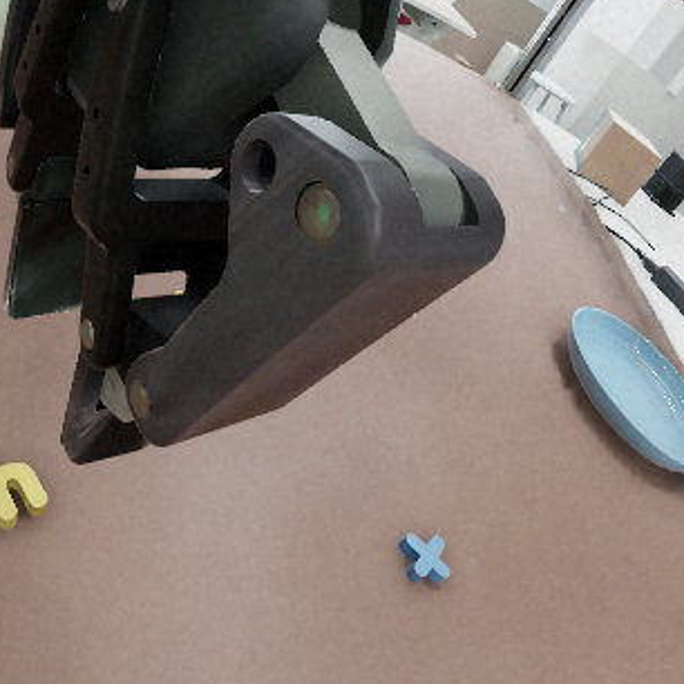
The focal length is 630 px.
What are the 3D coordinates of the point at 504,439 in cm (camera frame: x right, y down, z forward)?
(11.2, 6.6, 41.8)

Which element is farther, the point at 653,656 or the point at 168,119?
the point at 653,656

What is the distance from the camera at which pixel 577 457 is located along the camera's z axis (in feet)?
1.475

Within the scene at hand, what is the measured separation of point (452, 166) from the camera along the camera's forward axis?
0.073 meters

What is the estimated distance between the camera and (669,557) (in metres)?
0.419

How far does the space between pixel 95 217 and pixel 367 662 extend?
234 mm

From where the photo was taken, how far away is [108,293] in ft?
0.315

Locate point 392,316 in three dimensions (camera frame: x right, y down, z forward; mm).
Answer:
(6, -3, 81)

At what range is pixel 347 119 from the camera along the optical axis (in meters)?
0.067

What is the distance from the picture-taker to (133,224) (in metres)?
0.092

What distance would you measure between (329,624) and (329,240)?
23.9cm

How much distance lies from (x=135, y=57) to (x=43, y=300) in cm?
9.8

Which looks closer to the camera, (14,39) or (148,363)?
(148,363)

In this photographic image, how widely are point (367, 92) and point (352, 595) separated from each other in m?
0.252

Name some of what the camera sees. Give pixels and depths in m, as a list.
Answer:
- blue plate (647, 387): 0.599 m
- cardboard box (631, 157): 1.179 m

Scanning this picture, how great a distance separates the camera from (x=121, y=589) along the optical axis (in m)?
0.226

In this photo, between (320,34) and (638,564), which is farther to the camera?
(638,564)

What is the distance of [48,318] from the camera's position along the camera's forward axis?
30.8 cm
